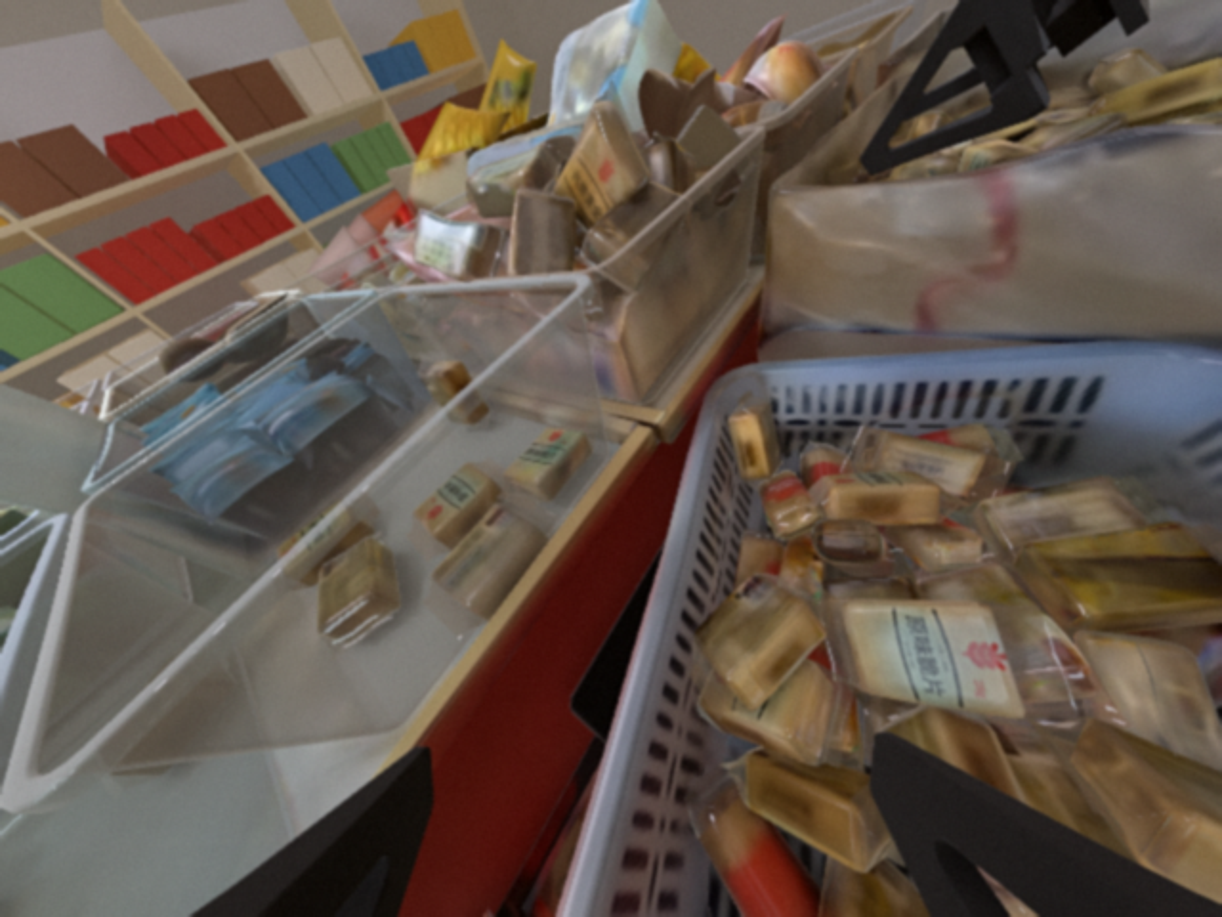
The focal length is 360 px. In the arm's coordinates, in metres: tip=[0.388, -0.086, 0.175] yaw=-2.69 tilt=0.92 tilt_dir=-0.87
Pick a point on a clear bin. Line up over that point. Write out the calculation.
Clear bin: at (663, 308)
Where the gripper would land: (735, 789)
Offset right in the image: about 0.022 m (measured parallel to the ground, though from here the point appears left of the landing spot)
Offset up in the image: about 0.295 m
Image right, in the arm's axes = (cos(yaw), sin(yaw)) = (cos(-2.69), sin(-2.69)) = (-0.900, -0.436)
Image up, in the arm's axes = (-sin(yaw), cos(yaw)) = (0.436, -0.900)
Move = offset right * image right + offset up * image up = 0.022 * (-0.900, -0.436) + 0.295 * (0.436, -0.900) = (0.109, -0.275) m
New position = tip + move = (0.388, -0.086) + (0.109, -0.275) = (0.497, -0.361) m
Distance to move = sqrt(0.109^2 + (-0.275)^2) = 0.296 m
Lined up before the move (within 0.02 m)? 0.296 >= 0.02, so no
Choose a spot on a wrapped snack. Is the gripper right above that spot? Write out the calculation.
Wrapped snack: at (997, 658)
Where the gripper would land: (735, 789)
Offset right in the image: about 0.135 m
Offset up in the image: about 0.043 m
Image right, in the arm's axes = (cos(yaw), sin(yaw)) = (cos(-2.69), sin(-2.69)) = (-0.900, -0.436)
Image up, in the arm's axes = (-sin(yaw), cos(yaw)) = (0.436, -0.900)
Move = offset right * image right + offset up * image up = 0.135 * (-0.900, -0.436) + 0.043 * (0.436, -0.900) = (-0.103, -0.098) m
New position = tip + move = (0.388, -0.086) + (-0.103, -0.098) = (0.285, -0.184) m
Distance to move = sqrt((-0.103)^2 + (-0.098)^2) = 0.142 m
Lined up (within 0.02 m)? 0.142 >= 0.02, so no
